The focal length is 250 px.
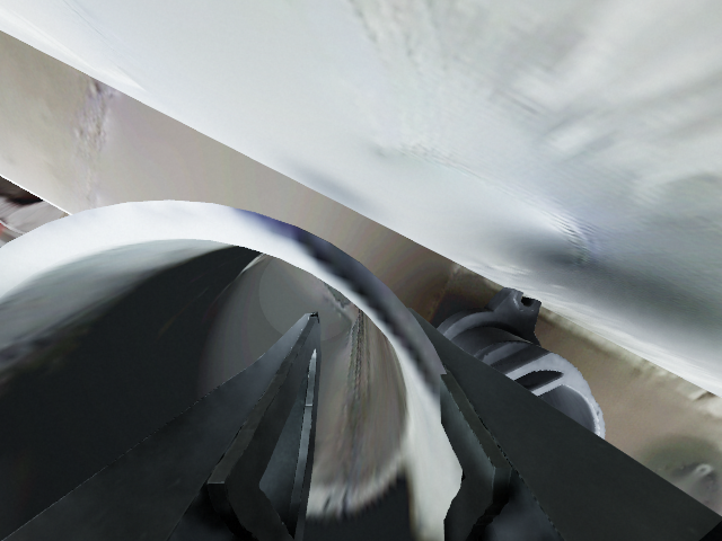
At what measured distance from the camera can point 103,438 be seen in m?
0.082

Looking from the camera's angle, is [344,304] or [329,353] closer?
[329,353]

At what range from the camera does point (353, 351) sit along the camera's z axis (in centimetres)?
18.1

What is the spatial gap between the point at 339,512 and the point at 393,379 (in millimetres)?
46

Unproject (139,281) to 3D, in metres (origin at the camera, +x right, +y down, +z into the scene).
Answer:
(-0.072, 0.003, 0.079)

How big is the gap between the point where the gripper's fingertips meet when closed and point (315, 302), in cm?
14.7

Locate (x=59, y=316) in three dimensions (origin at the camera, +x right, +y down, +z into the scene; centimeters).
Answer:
(-7.7, 1.2, 6.3)

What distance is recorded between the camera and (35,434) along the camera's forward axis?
0.066 meters

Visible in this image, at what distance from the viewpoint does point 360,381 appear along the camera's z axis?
0.452ft

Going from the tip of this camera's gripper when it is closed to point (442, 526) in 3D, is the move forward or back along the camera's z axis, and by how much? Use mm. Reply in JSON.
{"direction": "back", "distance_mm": 44}

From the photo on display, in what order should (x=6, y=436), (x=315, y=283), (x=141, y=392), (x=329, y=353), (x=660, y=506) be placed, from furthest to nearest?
(x=315, y=283), (x=329, y=353), (x=141, y=392), (x=6, y=436), (x=660, y=506)

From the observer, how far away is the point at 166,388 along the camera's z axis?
0.364 ft

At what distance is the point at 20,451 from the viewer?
2.49 inches

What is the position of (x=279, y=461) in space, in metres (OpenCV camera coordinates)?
(-0.024, 0.055, 0.071)

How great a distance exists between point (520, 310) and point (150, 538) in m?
0.250

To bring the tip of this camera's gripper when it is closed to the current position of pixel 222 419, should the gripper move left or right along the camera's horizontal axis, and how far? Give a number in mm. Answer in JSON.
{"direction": "left", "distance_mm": 23}

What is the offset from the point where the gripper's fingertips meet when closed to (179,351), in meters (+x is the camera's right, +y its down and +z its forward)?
(-0.090, 0.019, 0.024)

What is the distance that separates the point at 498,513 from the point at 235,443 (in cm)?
4.1

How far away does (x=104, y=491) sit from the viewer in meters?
0.032

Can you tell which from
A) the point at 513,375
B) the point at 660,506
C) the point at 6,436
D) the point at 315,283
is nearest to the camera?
the point at 660,506

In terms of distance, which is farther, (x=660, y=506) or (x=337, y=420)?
(x=337, y=420)

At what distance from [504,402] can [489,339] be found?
16.0 centimetres

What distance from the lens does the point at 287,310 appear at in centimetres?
23.9

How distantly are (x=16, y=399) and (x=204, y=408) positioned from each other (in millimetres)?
60

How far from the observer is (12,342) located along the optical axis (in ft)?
0.183

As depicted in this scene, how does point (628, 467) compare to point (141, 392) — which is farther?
point (141, 392)

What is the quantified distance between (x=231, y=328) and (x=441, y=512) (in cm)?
16.6
